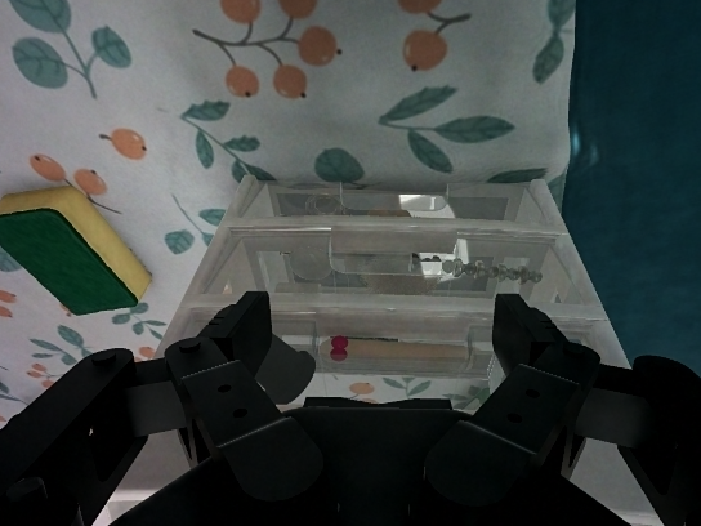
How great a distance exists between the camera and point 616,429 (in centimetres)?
9.7

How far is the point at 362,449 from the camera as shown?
0.248ft

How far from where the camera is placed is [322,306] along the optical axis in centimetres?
20.6

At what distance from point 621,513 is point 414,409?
0.103 meters

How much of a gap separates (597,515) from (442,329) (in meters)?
0.147

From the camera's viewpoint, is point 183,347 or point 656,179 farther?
point 656,179

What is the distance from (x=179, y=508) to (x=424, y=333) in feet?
0.519

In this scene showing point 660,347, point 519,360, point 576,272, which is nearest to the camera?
point 519,360

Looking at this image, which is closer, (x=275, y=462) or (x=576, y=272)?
(x=275, y=462)

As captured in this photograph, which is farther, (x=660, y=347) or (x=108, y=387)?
(x=660, y=347)

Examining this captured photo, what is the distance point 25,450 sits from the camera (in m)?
0.077

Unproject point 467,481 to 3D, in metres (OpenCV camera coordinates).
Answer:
(0.016, 0.030, 0.057)

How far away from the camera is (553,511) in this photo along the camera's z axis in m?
0.062

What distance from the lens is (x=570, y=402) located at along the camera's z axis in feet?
0.256

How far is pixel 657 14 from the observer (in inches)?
8.52

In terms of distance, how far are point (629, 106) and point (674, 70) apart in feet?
0.091

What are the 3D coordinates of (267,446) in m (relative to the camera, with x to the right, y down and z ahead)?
(-0.012, 0.028, 0.065)

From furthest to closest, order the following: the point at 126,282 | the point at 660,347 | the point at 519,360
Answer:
the point at 660,347
the point at 126,282
the point at 519,360

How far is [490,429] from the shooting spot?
70 millimetres

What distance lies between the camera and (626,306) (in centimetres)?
37.4

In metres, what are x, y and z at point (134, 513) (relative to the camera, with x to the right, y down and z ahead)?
(-0.032, 0.037, 0.065)

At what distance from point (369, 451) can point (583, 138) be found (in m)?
0.271

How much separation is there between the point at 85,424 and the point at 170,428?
2.4 cm
